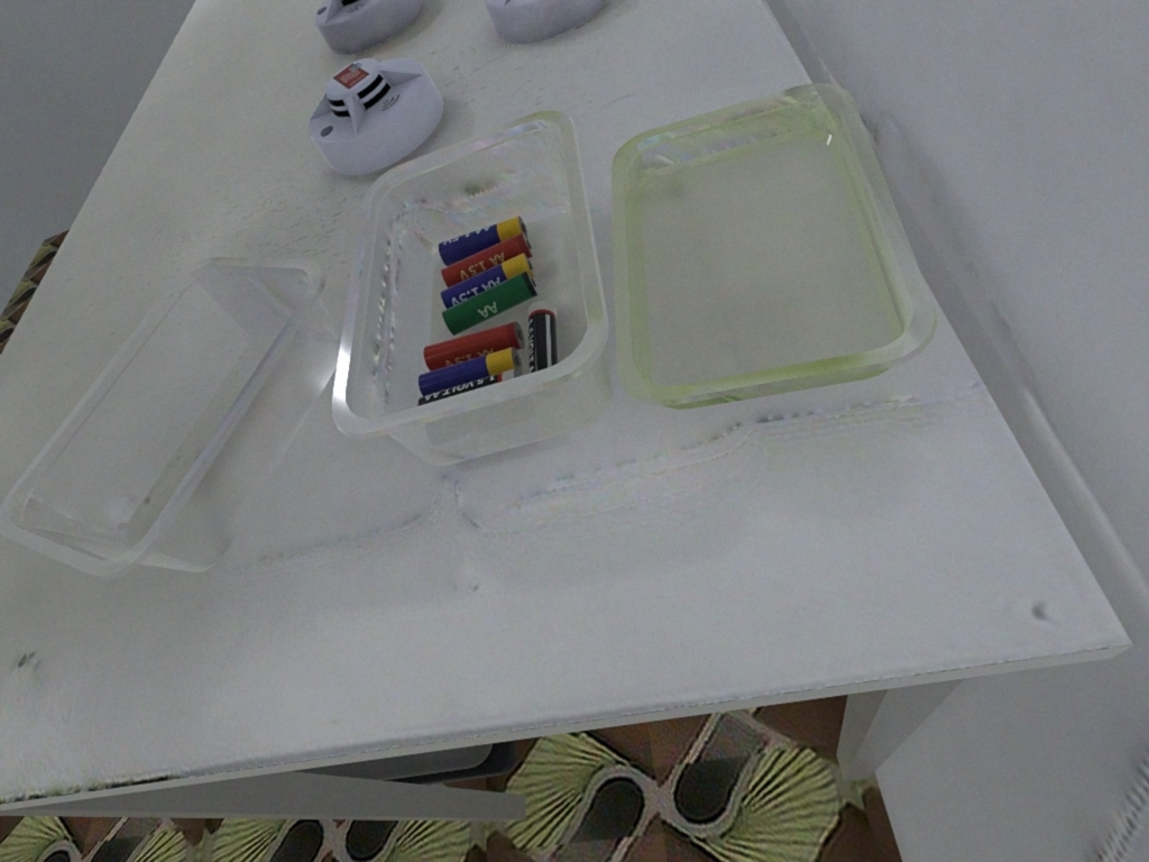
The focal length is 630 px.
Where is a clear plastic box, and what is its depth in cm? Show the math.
Position in the image: (217, 440)
Endpoints: (79, 571), (318, 263)
Apparent size = √((318 − 79)² + (571 − 263)²) = 390 px
Actual size ≈ 17.1 cm
Depth = focal length × actual size ÷ apparent size = 630 × 17.1 ÷ 390 = 27.6 cm
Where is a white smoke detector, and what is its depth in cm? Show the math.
Position in the image: (410, 106)
Endpoints: (318, 149), (429, 75)
Apparent size = √((429 − 318)² + (149 − 75)²) = 133 px
Actual size ≈ 9.2 cm
Depth = focal length × actual size ÷ apparent size = 630 × 9.2 ÷ 133 = 43.6 cm
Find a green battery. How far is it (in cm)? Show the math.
Position in the image: (481, 301)
Endpoints: (446, 324), (535, 281)
Apparent size = √((535 − 446)² + (324 − 281)²) = 99 px
Actual size ≈ 4.9 cm
Depth = focal length × actual size ÷ apparent size = 630 × 4.9 ÷ 99 = 31.2 cm
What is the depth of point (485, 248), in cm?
34.5
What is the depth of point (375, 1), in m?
0.541
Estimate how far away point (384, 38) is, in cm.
55.6
